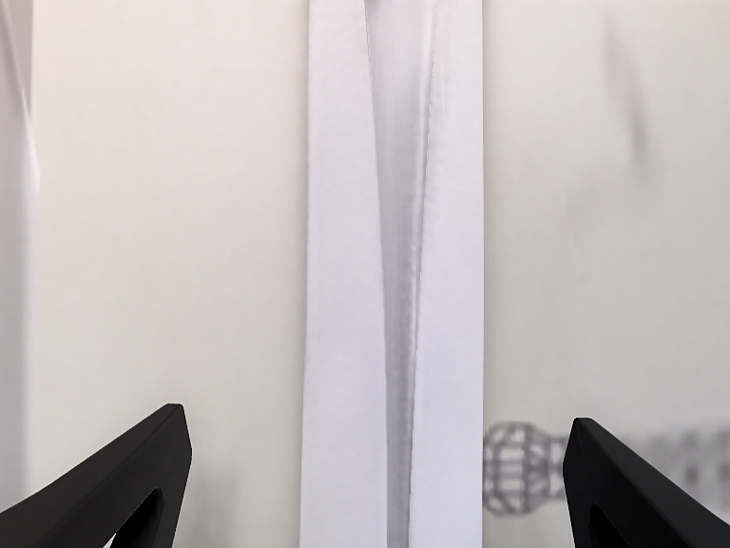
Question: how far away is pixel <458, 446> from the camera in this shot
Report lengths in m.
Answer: approximately 0.147 metres

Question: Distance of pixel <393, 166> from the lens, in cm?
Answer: approximately 15.4 centimetres

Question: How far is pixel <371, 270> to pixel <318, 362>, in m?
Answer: approximately 0.028 metres

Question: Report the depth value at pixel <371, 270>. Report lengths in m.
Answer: approximately 0.146 metres

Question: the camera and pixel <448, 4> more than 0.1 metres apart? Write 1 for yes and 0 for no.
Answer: 1

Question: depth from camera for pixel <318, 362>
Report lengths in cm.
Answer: approximately 15.1 centimetres

